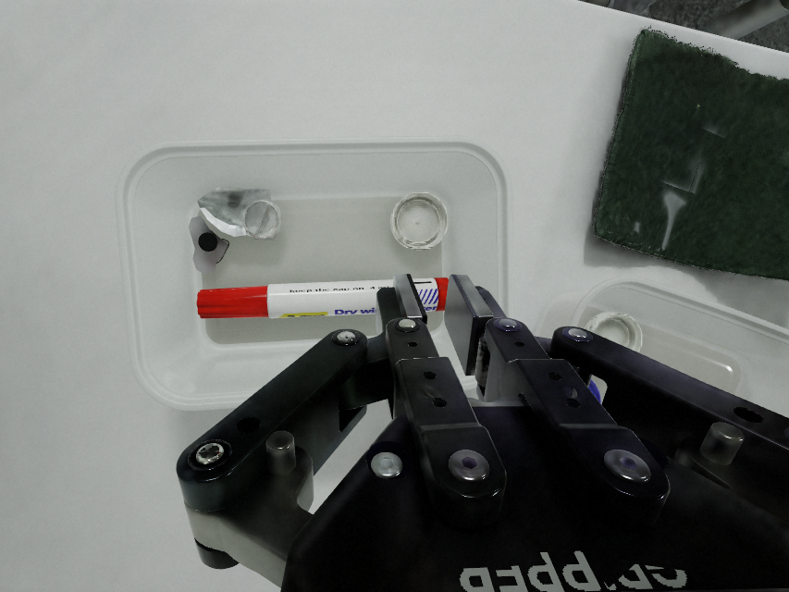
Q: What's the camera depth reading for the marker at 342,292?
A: 223 mm
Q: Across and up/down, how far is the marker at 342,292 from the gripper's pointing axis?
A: left by 34 mm; down by 23 mm
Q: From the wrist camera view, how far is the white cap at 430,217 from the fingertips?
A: 86 mm
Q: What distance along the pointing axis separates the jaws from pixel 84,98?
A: 99 mm
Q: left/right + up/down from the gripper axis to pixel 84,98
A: left by 166 mm; up by 69 mm
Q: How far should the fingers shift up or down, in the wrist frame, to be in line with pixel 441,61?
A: up by 87 mm
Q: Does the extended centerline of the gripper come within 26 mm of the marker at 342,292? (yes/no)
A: no
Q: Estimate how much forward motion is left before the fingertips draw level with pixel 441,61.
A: 120 mm
